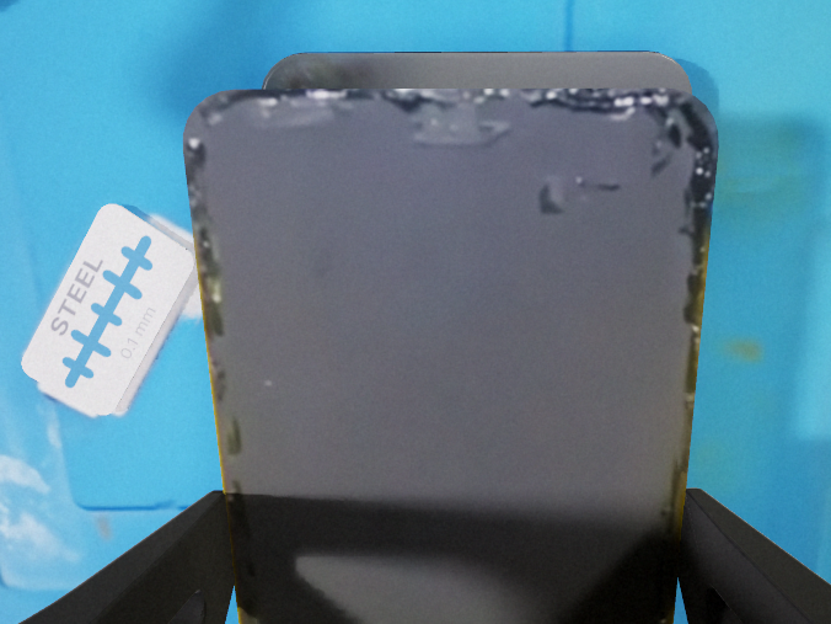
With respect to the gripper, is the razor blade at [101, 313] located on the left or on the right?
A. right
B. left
B
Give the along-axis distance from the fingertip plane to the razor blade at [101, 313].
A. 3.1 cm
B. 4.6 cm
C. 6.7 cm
A
